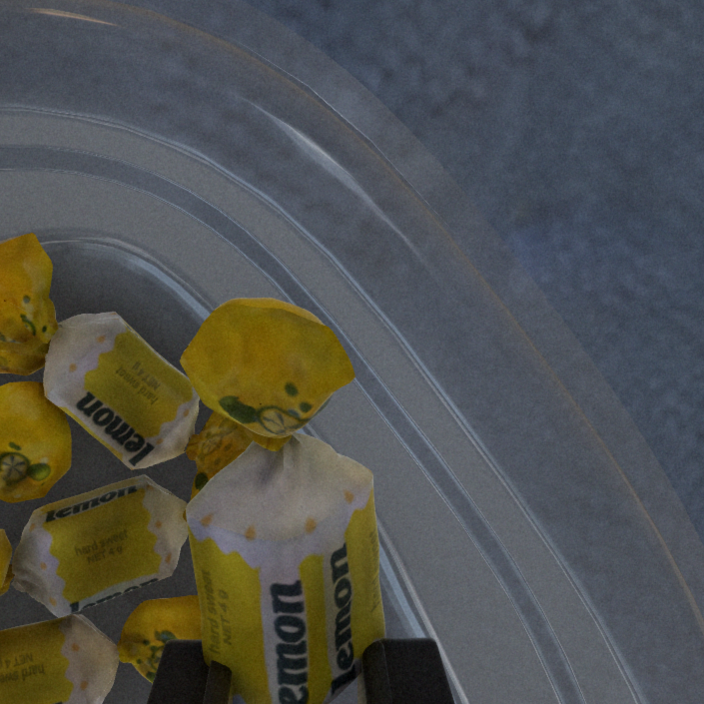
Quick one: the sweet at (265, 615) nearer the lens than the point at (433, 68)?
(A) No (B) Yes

(B) Yes

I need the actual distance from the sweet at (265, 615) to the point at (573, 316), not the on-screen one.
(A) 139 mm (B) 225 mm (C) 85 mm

(C) 85 mm

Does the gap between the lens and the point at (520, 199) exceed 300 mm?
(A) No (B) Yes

(A) No

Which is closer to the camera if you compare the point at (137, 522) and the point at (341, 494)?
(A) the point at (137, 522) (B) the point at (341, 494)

(B) the point at (341, 494)

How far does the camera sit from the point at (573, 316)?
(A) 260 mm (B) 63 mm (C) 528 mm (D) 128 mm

(D) 128 mm

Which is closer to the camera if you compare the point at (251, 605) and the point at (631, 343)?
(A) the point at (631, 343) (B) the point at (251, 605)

(B) the point at (251, 605)

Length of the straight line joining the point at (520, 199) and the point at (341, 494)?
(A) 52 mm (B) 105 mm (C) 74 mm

(C) 74 mm

